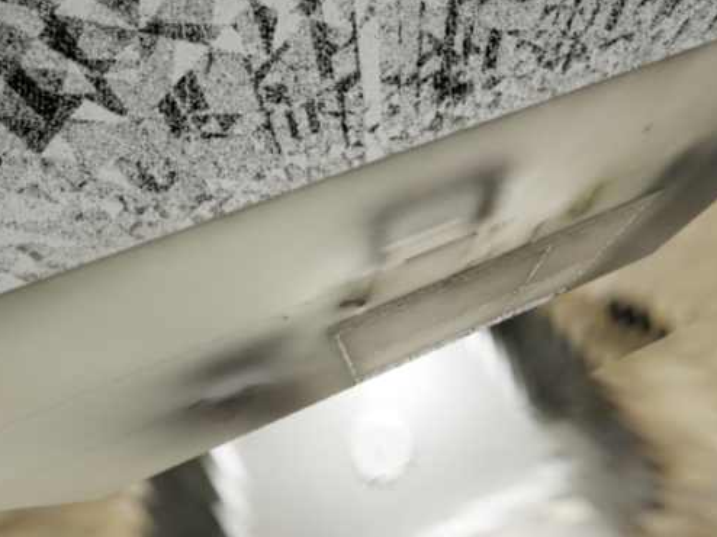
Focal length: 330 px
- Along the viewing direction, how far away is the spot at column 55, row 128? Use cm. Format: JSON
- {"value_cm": 42.8}
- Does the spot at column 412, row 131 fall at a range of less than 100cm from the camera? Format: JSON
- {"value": true}
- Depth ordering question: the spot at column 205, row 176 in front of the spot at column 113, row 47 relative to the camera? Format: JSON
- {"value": false}
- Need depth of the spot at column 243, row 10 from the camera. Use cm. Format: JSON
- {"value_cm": 40.3}
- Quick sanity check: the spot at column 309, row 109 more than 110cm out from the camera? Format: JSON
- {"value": false}
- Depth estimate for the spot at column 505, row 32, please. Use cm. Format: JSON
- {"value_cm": 55.5}
